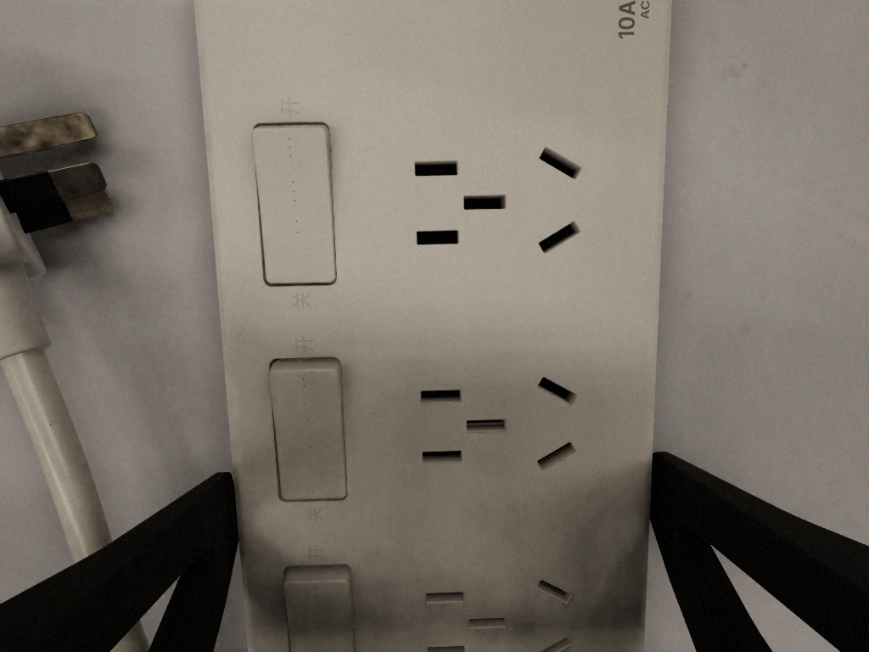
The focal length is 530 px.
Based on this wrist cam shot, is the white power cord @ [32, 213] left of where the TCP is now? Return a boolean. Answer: true
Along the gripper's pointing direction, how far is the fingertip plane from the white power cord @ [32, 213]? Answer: 0.030 metres more.
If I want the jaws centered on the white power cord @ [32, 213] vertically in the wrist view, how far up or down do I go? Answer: 0.053 metres up relative to the gripper axis.
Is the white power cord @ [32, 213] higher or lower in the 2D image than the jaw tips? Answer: The white power cord @ [32, 213] is higher in the 2D image.
